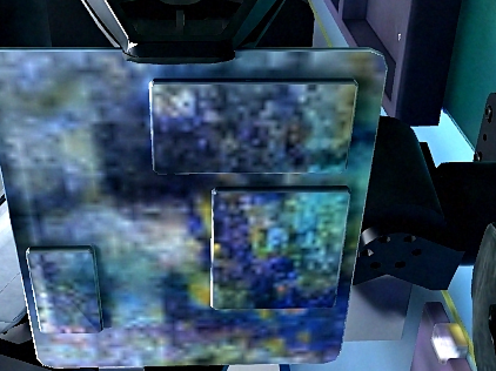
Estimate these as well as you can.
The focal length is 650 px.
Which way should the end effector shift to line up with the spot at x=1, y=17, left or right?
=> From what I can see, left.
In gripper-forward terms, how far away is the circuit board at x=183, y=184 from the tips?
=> 9 mm from the fingertips.
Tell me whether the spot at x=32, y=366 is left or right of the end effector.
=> Easy: left.
